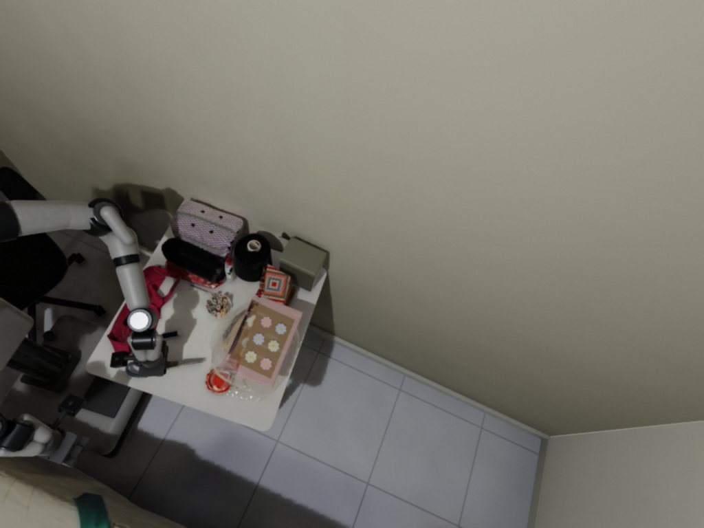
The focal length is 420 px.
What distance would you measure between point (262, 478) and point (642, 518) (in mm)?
1480

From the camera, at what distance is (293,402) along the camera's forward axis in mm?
2042

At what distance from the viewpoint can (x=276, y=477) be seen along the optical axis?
1.889 meters

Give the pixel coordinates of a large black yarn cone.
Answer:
[245,255]

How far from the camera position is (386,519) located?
6.235ft

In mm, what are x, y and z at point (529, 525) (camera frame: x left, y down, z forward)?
(-846, 1245, 1983)

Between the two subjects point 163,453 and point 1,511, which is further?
point 163,453

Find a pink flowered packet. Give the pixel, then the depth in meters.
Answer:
(260, 331), 1.286 meters

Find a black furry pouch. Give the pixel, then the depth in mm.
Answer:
(203, 262), 1376 mm

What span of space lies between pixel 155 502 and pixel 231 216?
128.6cm

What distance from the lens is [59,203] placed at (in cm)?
97.9

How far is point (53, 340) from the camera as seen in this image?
1773 mm

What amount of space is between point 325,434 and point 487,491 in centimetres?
84.3

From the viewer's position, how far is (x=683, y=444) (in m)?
1.435

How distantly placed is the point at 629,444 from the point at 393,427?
99.5 centimetres

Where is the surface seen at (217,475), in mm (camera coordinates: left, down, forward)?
(597, 939, 1849)

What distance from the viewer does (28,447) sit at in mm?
893

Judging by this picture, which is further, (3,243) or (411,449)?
(411,449)

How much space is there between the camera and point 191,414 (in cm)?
193.4

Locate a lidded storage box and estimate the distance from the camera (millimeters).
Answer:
(309, 263), 1384 millimeters

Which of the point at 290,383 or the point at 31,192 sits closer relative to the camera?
the point at 31,192
